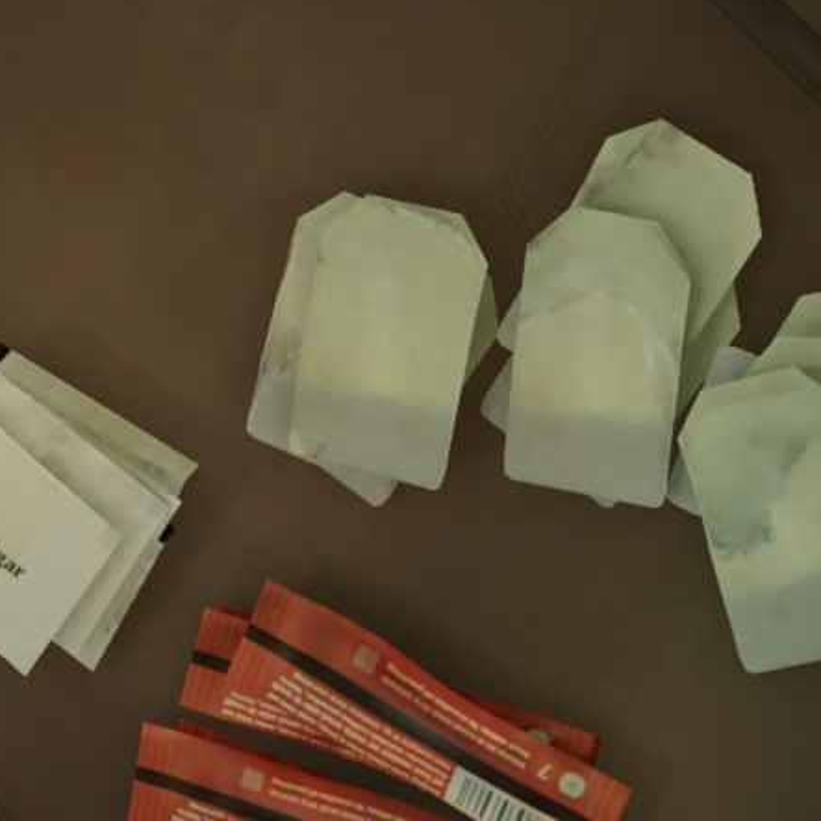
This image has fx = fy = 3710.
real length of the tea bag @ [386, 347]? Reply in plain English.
It measures roughly 0.061 m.
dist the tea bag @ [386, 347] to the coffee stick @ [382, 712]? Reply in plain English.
I get 0.082 m.
